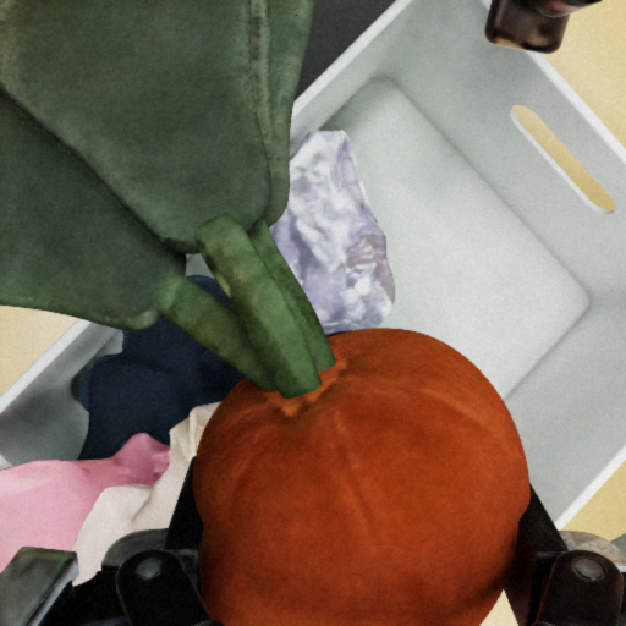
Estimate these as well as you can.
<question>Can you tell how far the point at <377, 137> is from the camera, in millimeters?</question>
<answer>~545 mm</answer>
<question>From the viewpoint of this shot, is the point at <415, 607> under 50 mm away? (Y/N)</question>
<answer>N</answer>
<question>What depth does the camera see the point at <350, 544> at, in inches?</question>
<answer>~4.9 in</answer>
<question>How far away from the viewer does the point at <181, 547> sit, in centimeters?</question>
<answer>~13.2 cm</answer>
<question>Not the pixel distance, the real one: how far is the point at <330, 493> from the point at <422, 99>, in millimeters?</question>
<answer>~457 mm</answer>
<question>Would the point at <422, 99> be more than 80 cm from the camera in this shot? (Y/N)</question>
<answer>N</answer>
